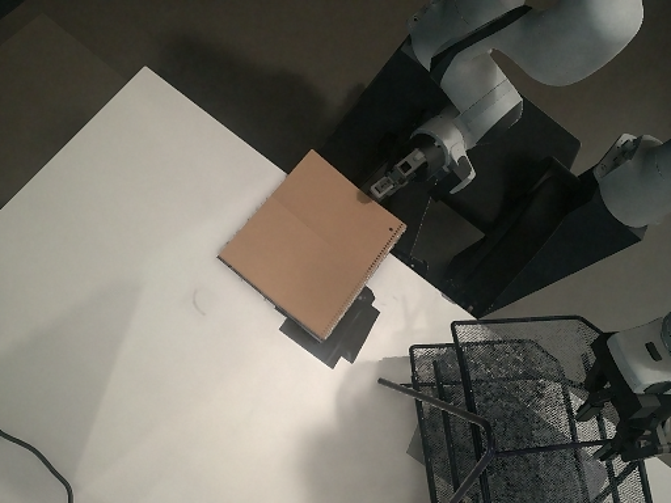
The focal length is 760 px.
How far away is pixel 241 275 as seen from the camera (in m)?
1.129

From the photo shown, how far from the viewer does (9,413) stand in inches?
37.49

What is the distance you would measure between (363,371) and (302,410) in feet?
0.388

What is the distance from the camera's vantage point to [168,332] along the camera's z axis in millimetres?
1064

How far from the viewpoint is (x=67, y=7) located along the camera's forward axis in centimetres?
201.2

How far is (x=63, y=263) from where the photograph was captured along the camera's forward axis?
1040 mm

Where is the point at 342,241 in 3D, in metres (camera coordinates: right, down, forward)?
(0.011, -0.016, 1.206)

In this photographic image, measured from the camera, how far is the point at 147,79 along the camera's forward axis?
118.6cm

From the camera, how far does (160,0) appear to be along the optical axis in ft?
6.989

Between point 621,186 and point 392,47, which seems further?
point 392,47

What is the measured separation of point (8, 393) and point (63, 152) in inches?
13.73

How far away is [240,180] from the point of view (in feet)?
3.899

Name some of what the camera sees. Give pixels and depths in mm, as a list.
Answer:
- spiral notebook (330,229): 1208 mm
- black mesh file tray (442,404): 991 mm

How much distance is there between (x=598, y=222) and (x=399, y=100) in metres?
0.494

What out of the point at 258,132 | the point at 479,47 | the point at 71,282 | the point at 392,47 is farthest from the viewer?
the point at 392,47

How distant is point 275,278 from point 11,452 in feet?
1.396

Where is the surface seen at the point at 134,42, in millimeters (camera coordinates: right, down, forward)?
(-542, -563, 2053)

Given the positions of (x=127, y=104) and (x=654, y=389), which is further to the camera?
(x=127, y=104)
